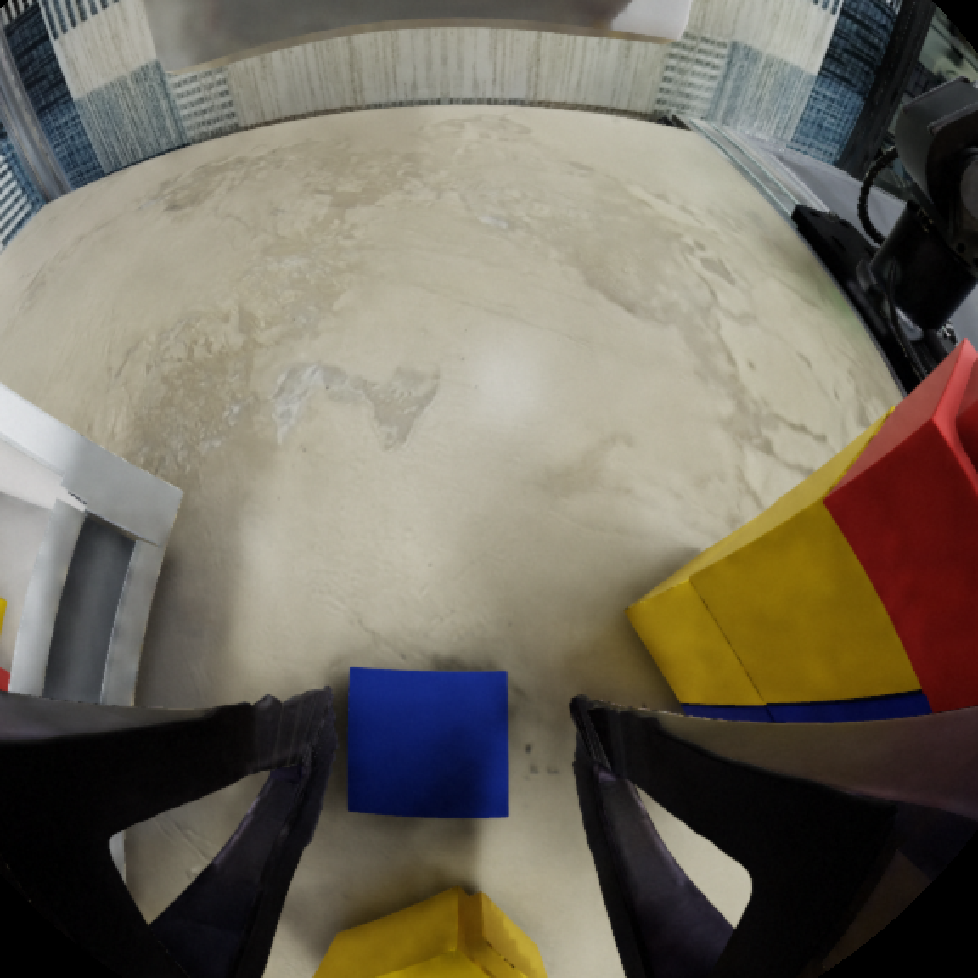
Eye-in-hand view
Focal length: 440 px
1. How far would my fingertips travel in a straight line to get to pixel (459, 460) in cm? A rough figure will do.
8 cm
2. How far do the fingertips need to slide left or right to match up with pixel (231, 286) in cm? A rough figure will do.
10 cm left
3. Sideways, where's pixel (603, 508) compared to the fingertips in cm? A rough figure will do.
4 cm right
4. How far up or down in the gripper frame must the TCP shift to be aligned with pixel (231, 286) in cm? A rough figure will do.
14 cm up
5. Would the hand remain short of pixel (231, 286) following a 6 cm forward move along its axis? (Y/N)
Y
